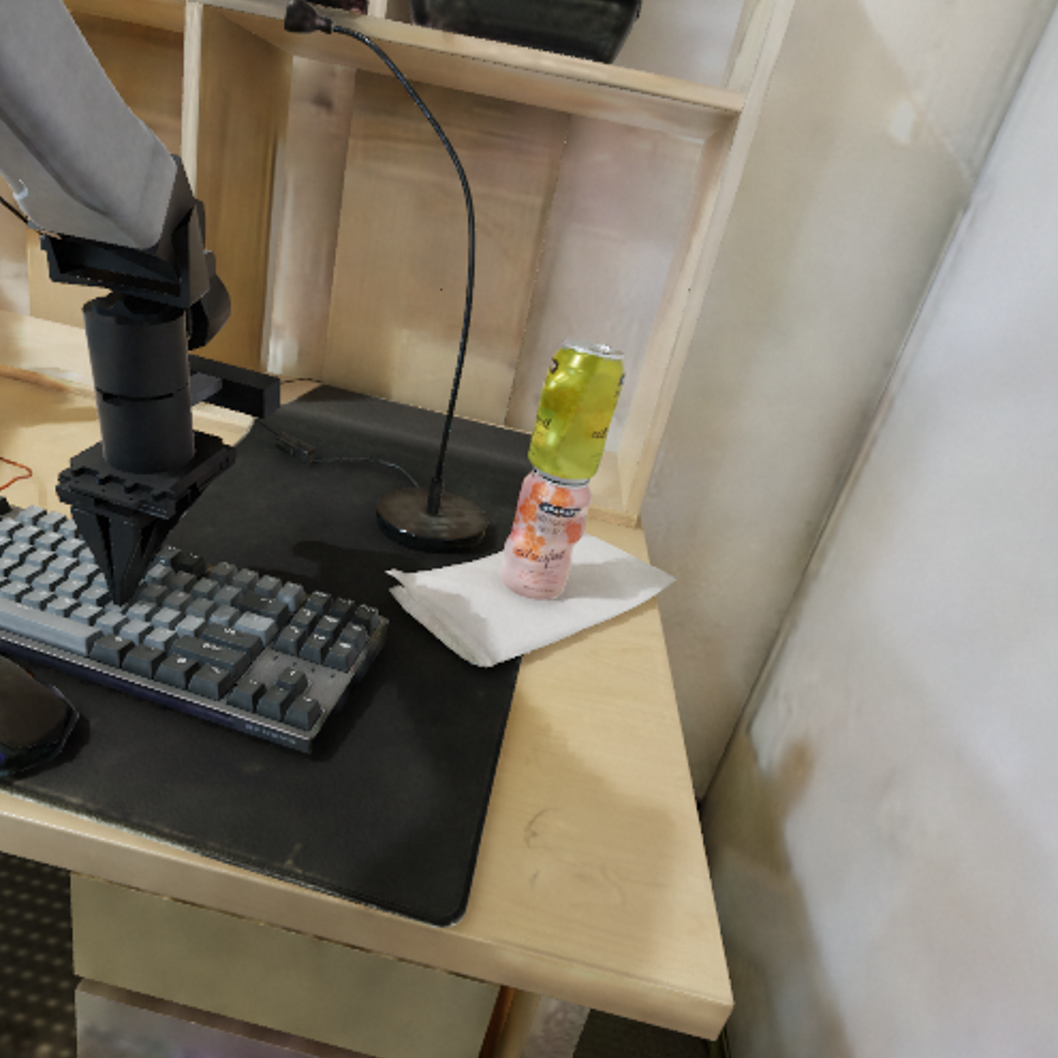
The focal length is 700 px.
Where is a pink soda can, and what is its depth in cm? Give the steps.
Position in the image: (550, 529)
Endpoints: (513, 525), (574, 543)
Size in the image = √((574 - 513)² + (543 - 525)²) = 64 px
True size ≈ 5.9 cm
Depth = focal length × true size / size in the image = 700 × 5.9 / 64 = 64.5 cm
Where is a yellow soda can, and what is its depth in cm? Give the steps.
Position in the image: (590, 385)
Endpoints: (555, 480), (595, 344)
Size in the image = √((595 - 555)² + (480 - 344)²) = 142 px
True size ≈ 12.6 cm
Depth = focal length × true size / size in the image = 700 × 12.6 / 142 = 62.1 cm
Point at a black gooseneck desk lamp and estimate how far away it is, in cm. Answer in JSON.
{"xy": [415, 509], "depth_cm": 75.3}
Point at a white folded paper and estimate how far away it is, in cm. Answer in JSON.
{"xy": [486, 629], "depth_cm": 59.2}
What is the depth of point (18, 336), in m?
1.047
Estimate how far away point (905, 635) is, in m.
0.860
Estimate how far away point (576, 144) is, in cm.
99.7
